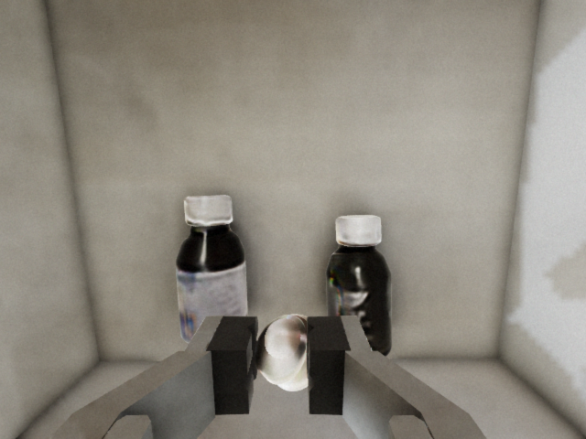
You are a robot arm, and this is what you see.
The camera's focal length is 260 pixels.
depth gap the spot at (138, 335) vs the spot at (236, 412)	151 mm
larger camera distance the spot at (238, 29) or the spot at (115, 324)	the spot at (115, 324)
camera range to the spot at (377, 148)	187 mm
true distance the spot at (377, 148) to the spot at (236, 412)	176 mm
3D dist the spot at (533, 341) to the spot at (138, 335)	300 mm
